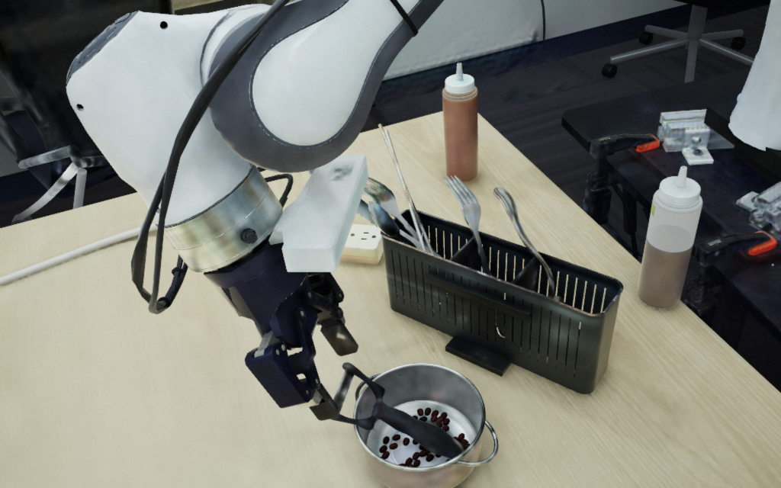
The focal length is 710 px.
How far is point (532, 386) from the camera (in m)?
0.737
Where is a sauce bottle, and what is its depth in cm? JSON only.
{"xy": [463, 128], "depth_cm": 98.1}
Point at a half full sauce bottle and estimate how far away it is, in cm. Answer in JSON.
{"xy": [666, 290], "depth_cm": 78.6}
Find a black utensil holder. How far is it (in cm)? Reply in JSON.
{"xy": [487, 351], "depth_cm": 77.1}
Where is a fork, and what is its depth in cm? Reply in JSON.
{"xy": [468, 205], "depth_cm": 76.0}
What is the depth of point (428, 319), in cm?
80.8
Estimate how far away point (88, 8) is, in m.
1.577
